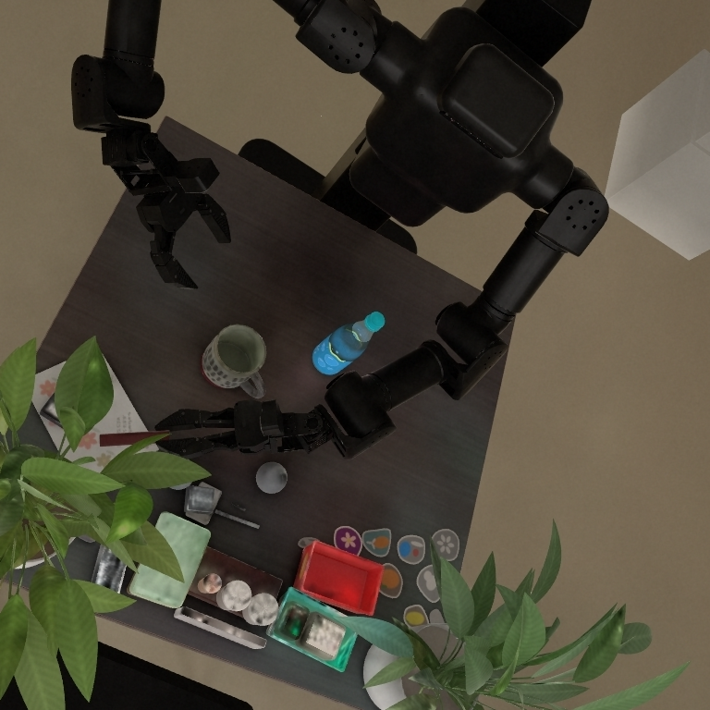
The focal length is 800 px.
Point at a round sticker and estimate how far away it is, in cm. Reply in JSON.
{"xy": [413, 555], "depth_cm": 157.1}
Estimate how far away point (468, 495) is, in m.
1.675
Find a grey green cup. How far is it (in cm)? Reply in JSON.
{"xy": [241, 354], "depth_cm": 154.2}
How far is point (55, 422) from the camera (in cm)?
133.9
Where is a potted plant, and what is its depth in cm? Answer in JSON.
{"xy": [397, 671], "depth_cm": 130.0}
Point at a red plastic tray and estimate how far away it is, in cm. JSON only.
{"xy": [319, 570], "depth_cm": 147.4}
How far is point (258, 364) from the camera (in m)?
1.477
